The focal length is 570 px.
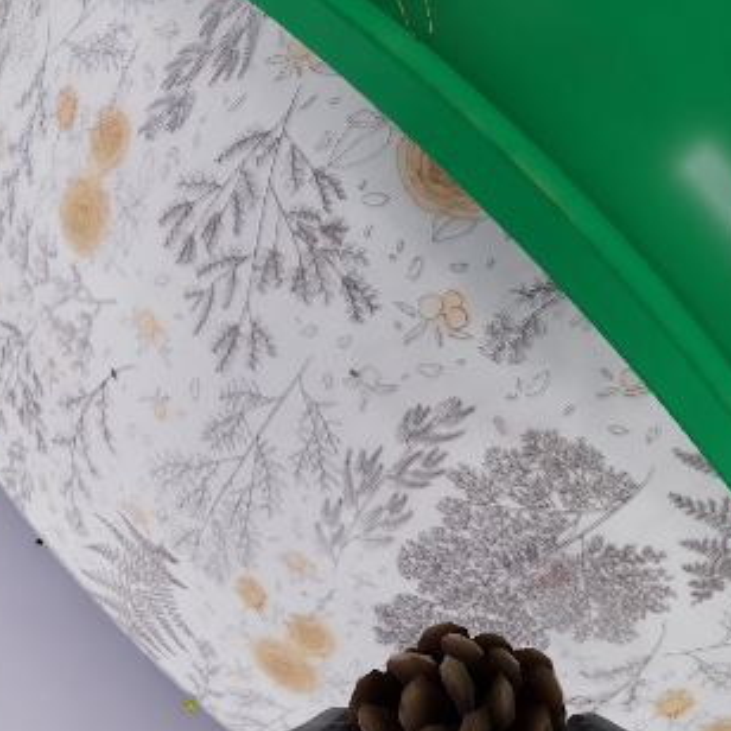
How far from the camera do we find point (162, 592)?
32.4cm

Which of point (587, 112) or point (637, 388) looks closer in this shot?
point (587, 112)

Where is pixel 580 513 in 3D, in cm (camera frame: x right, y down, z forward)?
(7.9, 5.4, 19.6)

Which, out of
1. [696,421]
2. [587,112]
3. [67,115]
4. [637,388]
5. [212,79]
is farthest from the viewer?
[67,115]

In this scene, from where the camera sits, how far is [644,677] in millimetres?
206

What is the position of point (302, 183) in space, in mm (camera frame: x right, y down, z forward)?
(-24, -66, 203)

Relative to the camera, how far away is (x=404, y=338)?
205 mm

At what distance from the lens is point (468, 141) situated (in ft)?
0.38

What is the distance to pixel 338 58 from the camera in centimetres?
12.0

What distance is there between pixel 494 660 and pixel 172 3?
0.839ft

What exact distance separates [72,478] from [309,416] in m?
0.19

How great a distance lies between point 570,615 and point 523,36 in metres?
0.22

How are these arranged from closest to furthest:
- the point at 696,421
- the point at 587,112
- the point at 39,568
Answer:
the point at 696,421 → the point at 587,112 → the point at 39,568

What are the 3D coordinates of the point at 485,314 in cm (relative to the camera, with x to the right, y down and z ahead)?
(4.0, -1.7, 19.0)

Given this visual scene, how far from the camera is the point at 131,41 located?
8.46 inches

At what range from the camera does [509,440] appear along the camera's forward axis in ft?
0.66

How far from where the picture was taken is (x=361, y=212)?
0.20 metres

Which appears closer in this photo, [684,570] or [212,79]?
[684,570]

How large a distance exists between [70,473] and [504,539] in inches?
10.47

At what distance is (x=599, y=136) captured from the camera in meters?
0.15

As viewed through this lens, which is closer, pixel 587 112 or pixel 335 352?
pixel 587 112

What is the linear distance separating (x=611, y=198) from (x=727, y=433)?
0.08 meters

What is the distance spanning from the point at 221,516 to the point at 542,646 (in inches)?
6.53
